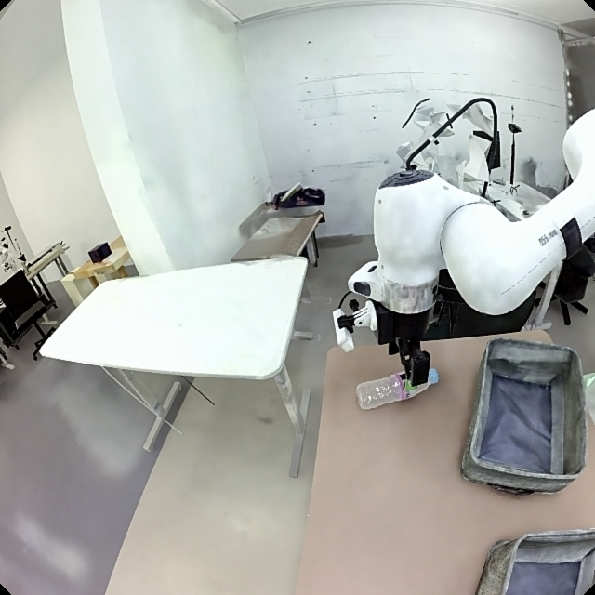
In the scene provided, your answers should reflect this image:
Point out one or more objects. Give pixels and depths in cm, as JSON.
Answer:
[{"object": "grey fabric basket", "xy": [550, 414], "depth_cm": 37.8}]

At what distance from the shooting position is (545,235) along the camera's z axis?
18.8 centimetres

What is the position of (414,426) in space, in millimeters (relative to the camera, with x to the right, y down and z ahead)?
(221, 244, 470)

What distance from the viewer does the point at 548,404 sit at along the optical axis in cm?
39.5

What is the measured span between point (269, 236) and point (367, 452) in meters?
1.549

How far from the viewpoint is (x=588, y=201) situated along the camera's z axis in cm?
15.8

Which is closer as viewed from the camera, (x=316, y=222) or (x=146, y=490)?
(x=146, y=490)

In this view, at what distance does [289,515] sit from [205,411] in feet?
2.777

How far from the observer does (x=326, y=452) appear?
0.467m

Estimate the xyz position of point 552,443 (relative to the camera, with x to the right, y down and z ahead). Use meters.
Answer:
(0.477, 0.274, 0.327)

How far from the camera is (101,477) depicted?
1.241 m

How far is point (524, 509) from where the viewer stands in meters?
0.266

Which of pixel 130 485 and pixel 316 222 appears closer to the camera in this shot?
pixel 130 485

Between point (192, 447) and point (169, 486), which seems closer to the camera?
point (169, 486)

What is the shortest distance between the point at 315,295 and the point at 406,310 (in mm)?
2083

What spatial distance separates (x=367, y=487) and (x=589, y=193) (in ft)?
1.673

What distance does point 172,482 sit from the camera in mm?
1230

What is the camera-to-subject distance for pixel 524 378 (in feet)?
1.490
